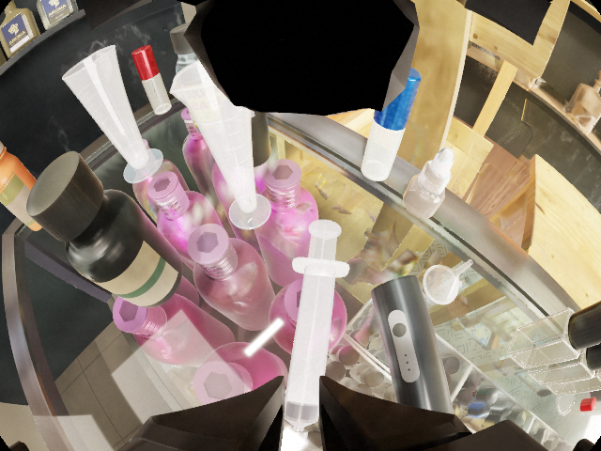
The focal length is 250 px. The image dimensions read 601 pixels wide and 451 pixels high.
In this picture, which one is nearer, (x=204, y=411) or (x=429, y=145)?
(x=204, y=411)

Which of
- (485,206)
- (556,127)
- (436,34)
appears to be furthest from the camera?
(485,206)

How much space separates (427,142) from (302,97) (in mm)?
284

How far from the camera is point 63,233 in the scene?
74mm

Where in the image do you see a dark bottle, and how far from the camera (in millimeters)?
(112, 260), 96 millimeters

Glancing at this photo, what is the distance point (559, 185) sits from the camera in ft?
0.945

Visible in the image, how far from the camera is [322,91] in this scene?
1.9cm

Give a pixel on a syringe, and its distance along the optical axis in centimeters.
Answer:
(306,337), 10.5 centimeters

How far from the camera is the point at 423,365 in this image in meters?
0.103

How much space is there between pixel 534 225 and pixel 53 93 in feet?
3.224

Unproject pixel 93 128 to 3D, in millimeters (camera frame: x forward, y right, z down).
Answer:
(492, -567, -266)

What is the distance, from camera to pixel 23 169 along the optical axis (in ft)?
0.476

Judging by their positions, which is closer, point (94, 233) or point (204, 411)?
point (204, 411)

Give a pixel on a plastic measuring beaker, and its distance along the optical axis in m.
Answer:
(110, 112), 0.146 m

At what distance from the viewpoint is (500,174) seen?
868mm

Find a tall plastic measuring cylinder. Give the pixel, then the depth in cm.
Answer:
[230,140], 11.4 cm

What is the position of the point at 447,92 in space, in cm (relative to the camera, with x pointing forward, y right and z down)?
(19.2, 14.2, -12.8)

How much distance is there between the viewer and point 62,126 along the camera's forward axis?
410 millimetres

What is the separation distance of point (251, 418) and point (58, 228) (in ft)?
0.339

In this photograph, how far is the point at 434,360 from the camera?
0.104 m

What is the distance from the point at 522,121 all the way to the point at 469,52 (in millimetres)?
347
